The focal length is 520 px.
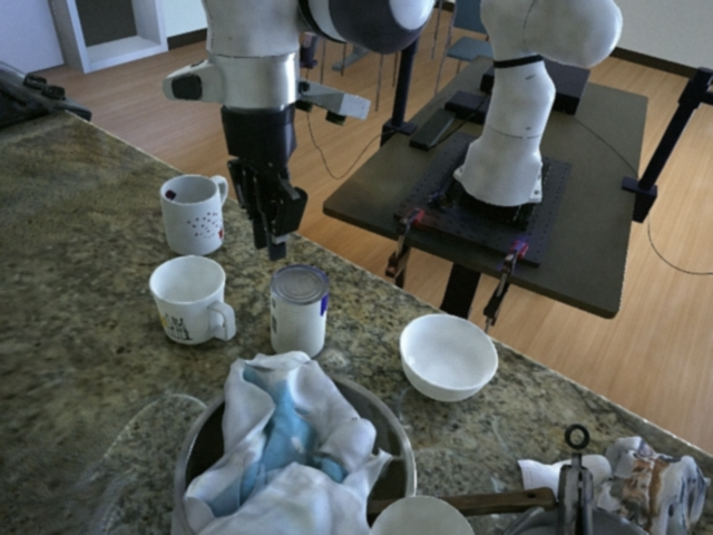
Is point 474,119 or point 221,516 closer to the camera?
point 221,516

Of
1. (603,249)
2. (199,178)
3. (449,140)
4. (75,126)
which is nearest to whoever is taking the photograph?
(199,178)

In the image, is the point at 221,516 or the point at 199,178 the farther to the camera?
the point at 199,178

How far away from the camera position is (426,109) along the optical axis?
4.886 ft

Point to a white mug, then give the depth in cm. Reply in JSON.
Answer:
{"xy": [183, 291], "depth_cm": 74.3}

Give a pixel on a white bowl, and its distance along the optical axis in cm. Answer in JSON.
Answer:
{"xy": [453, 358], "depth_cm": 72.2}

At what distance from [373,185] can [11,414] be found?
0.792m

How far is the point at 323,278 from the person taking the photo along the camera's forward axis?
0.684 metres

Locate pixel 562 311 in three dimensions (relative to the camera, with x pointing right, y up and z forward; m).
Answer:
(0.836, -0.179, 2.133)

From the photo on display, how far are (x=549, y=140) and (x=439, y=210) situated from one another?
0.538 metres

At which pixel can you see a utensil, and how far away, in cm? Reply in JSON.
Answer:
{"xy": [575, 476], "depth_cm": 44.6}

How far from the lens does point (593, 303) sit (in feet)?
3.070

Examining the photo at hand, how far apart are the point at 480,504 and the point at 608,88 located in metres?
1.734

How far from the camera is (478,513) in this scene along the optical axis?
18.28 inches

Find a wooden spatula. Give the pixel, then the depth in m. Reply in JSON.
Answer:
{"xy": [547, 495], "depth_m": 0.457}

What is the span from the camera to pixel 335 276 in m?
0.851

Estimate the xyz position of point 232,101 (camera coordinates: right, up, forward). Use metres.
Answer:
(-0.117, 0.156, 0.494)

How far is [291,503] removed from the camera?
47.4 centimetres

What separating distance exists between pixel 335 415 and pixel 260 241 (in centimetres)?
22.1

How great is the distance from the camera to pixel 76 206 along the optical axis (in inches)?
36.42

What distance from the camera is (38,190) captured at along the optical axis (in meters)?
0.952
